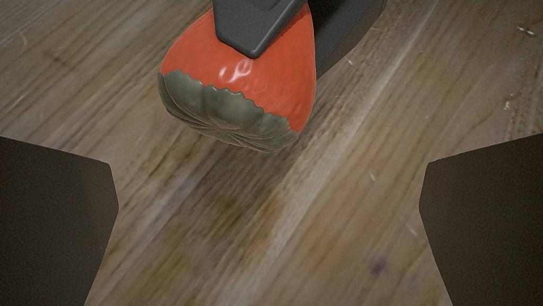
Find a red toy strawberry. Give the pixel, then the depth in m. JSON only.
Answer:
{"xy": [247, 89], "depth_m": 0.131}

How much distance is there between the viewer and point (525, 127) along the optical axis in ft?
1.129

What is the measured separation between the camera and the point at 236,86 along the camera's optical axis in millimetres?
131

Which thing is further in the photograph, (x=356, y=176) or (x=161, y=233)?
(x=356, y=176)

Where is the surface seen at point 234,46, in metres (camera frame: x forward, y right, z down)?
(0.132, -0.009, -0.026)

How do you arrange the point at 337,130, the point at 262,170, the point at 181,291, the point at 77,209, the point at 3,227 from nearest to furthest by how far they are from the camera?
the point at 3,227 → the point at 77,209 → the point at 181,291 → the point at 262,170 → the point at 337,130

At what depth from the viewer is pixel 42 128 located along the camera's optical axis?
29.0 centimetres

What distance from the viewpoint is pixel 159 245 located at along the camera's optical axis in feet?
0.858

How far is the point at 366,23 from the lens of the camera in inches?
8.01

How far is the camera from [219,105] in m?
0.132

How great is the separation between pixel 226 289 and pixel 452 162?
0.183 m

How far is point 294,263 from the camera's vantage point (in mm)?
266

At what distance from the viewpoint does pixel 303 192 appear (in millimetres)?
291

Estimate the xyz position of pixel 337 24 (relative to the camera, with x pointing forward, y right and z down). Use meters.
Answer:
(0.189, 0.023, -0.045)

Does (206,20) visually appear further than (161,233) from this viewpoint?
No

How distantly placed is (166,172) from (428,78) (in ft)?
0.603

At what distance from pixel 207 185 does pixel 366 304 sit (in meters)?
0.099
